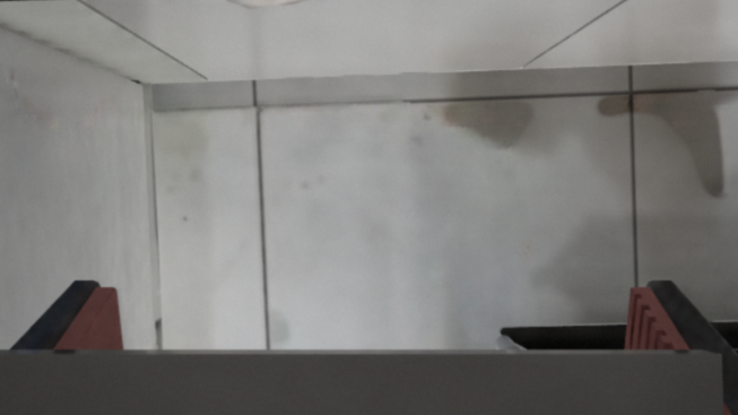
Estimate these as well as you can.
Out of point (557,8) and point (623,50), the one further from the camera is point (623,50).
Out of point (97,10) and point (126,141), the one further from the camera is point (126,141).
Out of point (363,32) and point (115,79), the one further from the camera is point (115,79).
